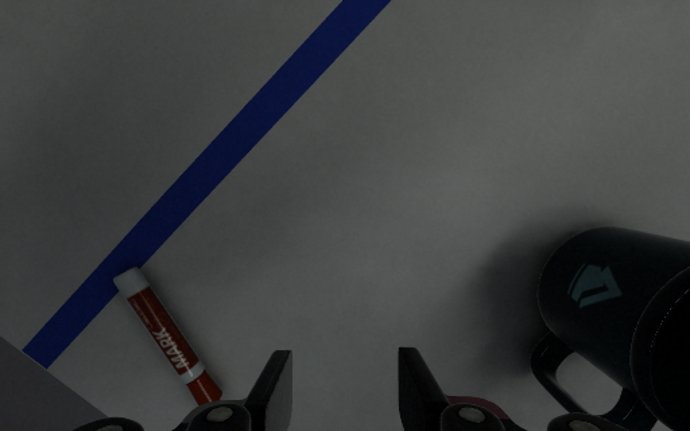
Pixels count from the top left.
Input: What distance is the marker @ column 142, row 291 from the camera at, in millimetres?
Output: 226 millimetres
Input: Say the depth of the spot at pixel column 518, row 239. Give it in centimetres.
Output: 24 centimetres
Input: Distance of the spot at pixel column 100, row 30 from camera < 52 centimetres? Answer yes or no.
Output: Yes
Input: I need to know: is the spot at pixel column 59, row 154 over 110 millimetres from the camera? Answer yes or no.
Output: Yes
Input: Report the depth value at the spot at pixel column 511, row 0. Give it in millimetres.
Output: 220 millimetres
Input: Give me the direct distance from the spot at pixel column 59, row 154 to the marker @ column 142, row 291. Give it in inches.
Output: 4 inches
